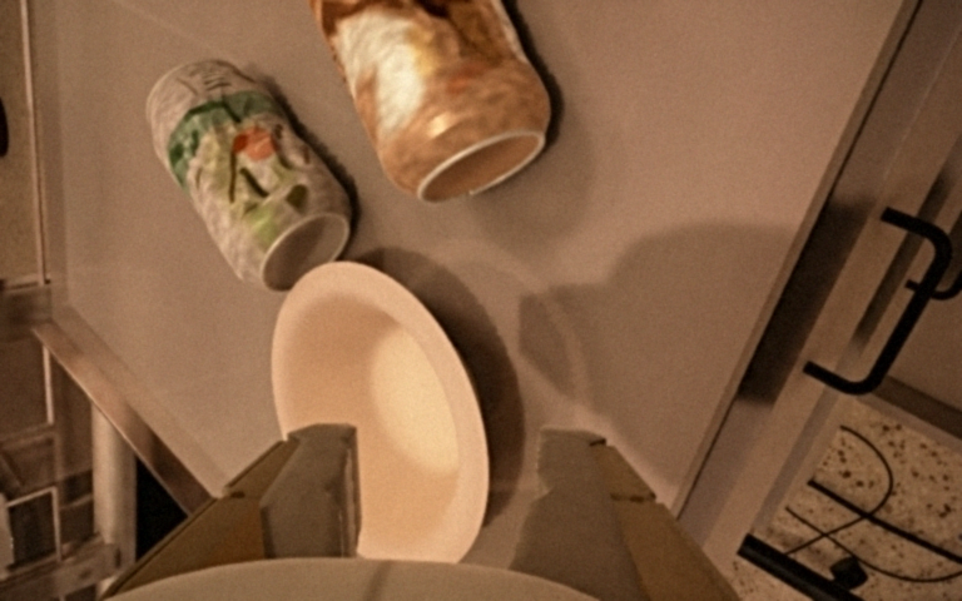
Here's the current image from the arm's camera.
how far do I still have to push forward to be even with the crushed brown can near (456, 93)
About 3 inches along the axis.
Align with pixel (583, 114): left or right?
Going by the photo, right.
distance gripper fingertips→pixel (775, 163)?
Pixel (775, 163) is 5 inches away.
